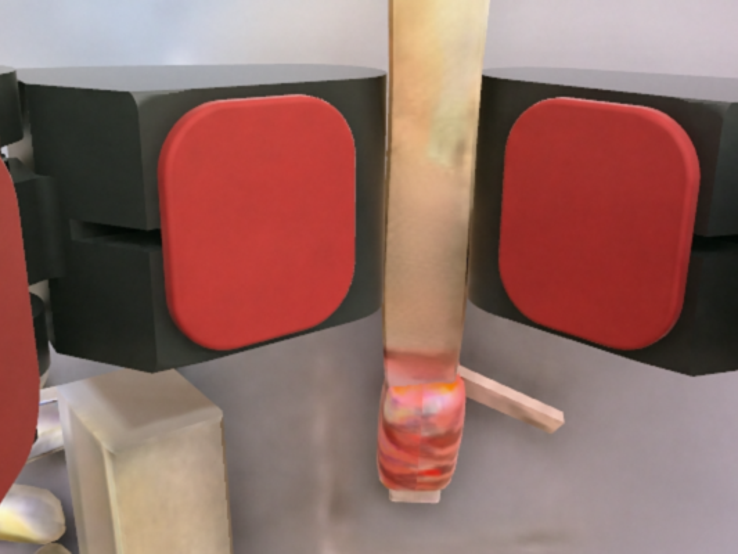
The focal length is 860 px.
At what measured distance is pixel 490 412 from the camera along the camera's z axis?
0.669 feet

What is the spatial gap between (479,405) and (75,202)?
4.64 inches

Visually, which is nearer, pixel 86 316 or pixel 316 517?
pixel 86 316

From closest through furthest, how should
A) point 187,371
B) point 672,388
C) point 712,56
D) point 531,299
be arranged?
point 531,299
point 712,56
point 672,388
point 187,371

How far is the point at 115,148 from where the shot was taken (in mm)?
109

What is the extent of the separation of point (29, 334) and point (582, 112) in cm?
7.6

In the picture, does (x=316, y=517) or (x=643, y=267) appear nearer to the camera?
(x=643, y=267)

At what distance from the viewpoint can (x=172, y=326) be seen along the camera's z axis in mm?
117

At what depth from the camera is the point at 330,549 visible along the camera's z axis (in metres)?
0.225

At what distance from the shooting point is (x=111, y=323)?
11.8cm

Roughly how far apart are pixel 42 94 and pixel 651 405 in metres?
0.147

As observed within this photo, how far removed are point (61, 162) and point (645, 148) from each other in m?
0.076

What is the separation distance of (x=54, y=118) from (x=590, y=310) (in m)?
0.078

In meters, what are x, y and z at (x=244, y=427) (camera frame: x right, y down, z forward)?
(-0.031, 0.038, 0.217)

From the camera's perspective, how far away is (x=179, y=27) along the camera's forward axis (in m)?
0.187

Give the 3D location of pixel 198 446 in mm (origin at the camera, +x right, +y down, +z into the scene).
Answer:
(-36, 36, 184)

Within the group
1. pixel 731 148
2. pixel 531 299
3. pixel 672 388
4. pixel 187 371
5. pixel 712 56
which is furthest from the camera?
pixel 187 371

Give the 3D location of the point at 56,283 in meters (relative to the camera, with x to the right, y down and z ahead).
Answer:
(-0.043, 0.001, 0.120)

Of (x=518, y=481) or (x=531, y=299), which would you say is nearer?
(x=531, y=299)

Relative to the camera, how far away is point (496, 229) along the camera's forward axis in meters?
0.136

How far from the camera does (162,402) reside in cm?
19.1

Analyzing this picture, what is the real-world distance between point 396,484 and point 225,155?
10.3 centimetres

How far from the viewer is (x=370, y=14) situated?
17.9 centimetres
